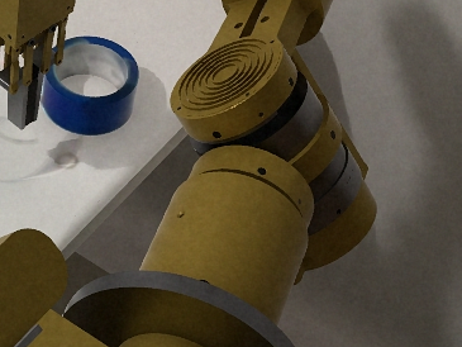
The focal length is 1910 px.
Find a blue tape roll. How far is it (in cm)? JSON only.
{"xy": [77, 58], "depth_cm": 210.1}
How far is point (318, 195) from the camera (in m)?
1.393
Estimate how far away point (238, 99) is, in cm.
135.3
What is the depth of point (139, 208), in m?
2.738
